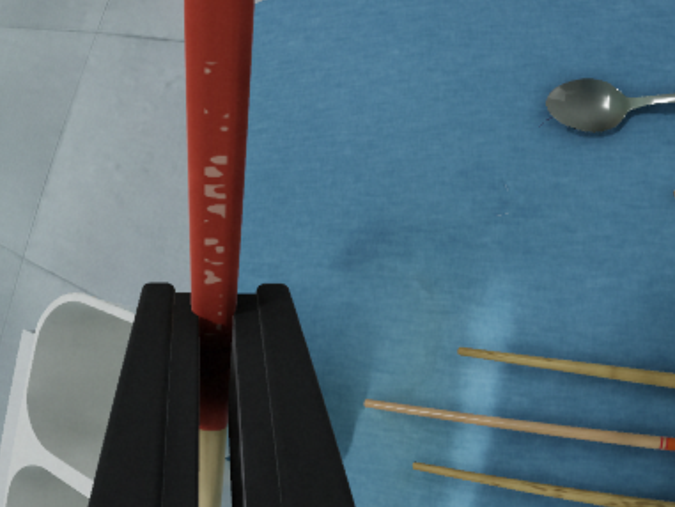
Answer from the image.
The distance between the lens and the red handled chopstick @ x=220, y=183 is 5.8 cm.
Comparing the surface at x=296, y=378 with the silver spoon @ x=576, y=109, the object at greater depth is the silver spoon @ x=576, y=109.
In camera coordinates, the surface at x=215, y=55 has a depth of 4.8 cm.
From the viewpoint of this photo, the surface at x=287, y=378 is 6.3 cm away.
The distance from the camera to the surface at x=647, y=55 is 27.4 cm.
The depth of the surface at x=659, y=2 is 27.3 cm.
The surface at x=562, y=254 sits 28.2 cm from the camera.
